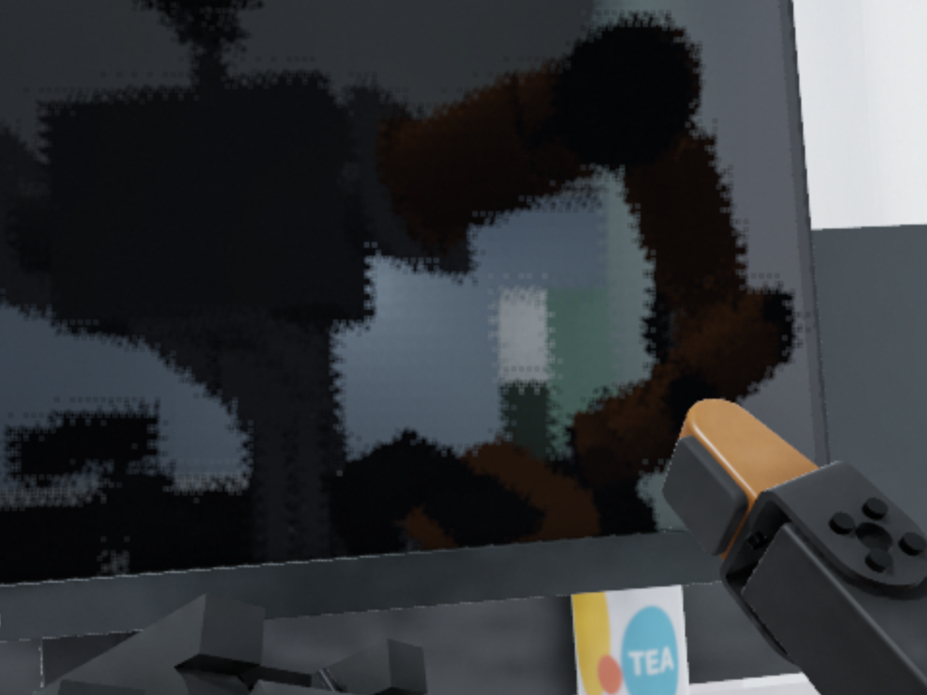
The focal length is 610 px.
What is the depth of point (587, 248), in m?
0.216
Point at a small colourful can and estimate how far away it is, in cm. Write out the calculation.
Location: (649, 655)
Edges: (578, 690), (688, 682)
Size in pixels = sqrt((688 - 578)^2 + (690 - 682)^2) = 110 px
Real size ≈ 5.1 cm
Depth = focal length * real size / size in pixels = 610 * 5.1 / 110 = 28.3 cm
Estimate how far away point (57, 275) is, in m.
0.207
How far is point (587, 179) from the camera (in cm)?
21.6
